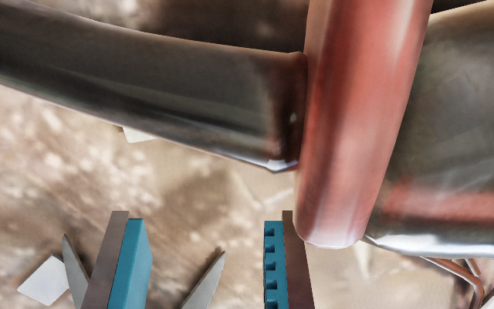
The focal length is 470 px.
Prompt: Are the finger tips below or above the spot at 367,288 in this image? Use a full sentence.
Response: The finger tips appear above the spot at 367,288 in the image.

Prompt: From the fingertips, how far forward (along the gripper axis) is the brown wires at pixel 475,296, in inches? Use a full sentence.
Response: For the fingertips to be even with the brown wires at pixel 475,296, the arm must advance 0.4in.

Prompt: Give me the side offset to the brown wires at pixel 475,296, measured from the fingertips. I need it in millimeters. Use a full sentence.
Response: I need to move sideways to line up with the brown wires at pixel 475,296, and the move is 78mm to the right.

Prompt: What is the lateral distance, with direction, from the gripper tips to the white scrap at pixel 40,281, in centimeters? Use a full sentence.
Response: For the fingers to line up with the white scrap at pixel 40,281, the hand should shift 5.5cm to the left.

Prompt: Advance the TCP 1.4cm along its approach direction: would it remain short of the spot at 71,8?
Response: yes

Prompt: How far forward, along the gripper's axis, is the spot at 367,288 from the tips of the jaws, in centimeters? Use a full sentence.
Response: Depth-wise, along the approach, the spot at 367,288 lies in front of the fingers by 1.7cm.

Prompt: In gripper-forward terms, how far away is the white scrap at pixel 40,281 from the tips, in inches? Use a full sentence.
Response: The remaining forward travel before the fingers are even with the white scrap at pixel 40,281 is 0.6in.

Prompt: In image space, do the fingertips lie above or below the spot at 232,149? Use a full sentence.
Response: In the photo, the fingertips are below the spot at 232,149.

